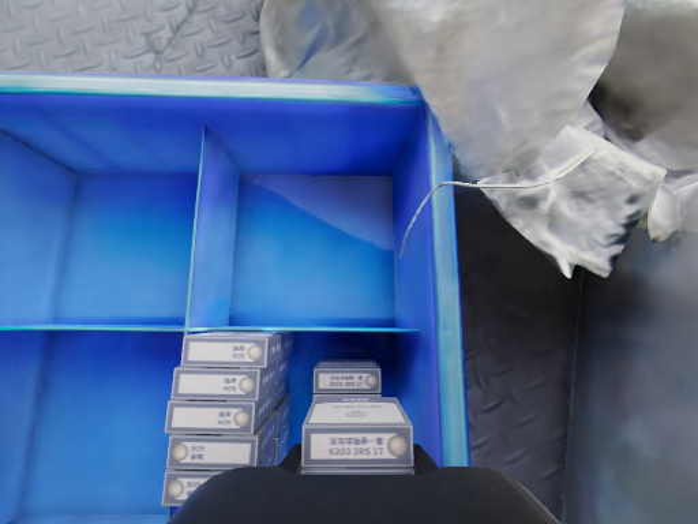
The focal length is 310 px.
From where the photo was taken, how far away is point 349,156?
9.88 inches

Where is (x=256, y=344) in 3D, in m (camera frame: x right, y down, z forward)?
(-0.049, 0.044, 0.167)

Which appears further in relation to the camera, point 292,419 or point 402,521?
point 292,419

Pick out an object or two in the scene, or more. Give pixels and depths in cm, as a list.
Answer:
- small grey box [342,435]: 12.7 cm

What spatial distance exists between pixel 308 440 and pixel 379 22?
225 mm

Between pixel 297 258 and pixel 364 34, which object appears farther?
pixel 297 258

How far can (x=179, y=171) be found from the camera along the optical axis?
275 millimetres

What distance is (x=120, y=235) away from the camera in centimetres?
26.9

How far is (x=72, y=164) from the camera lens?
0.263 meters

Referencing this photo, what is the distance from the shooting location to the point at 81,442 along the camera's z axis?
24.0 cm

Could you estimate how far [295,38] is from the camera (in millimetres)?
243

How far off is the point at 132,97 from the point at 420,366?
0.781ft

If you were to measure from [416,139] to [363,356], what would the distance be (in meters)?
0.168

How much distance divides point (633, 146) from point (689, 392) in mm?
180

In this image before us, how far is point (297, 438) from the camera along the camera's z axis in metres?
0.244

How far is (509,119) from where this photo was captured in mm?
138

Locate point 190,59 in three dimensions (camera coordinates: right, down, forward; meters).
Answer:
(-0.154, -0.196, 0.304)

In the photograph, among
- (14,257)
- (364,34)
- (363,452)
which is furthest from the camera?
(14,257)
